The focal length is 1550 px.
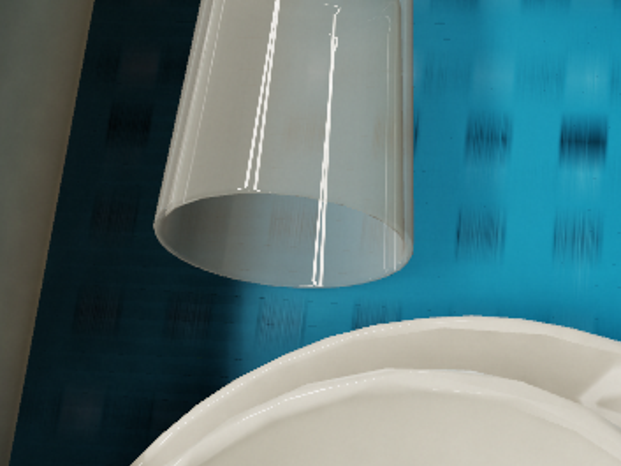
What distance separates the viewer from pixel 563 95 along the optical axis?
31.0 centimetres

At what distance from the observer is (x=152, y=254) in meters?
0.316

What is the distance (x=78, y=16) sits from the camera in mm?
329

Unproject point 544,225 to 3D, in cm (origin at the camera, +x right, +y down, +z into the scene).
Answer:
(4.6, -0.1, 30.2)

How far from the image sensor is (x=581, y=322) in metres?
0.294

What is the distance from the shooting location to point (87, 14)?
33.4 cm

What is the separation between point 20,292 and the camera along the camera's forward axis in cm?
30.8

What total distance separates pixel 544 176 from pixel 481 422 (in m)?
0.076

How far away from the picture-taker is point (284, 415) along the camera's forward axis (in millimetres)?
241

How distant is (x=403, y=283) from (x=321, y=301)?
1.7cm

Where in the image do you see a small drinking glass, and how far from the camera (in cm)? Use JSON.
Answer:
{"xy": [294, 115], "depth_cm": 26.9}

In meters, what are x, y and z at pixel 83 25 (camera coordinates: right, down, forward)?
(-0.048, -0.044, 0.332)

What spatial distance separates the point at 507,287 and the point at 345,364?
40 millimetres

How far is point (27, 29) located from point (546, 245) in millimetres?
110

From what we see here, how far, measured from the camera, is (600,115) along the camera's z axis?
12.08 inches
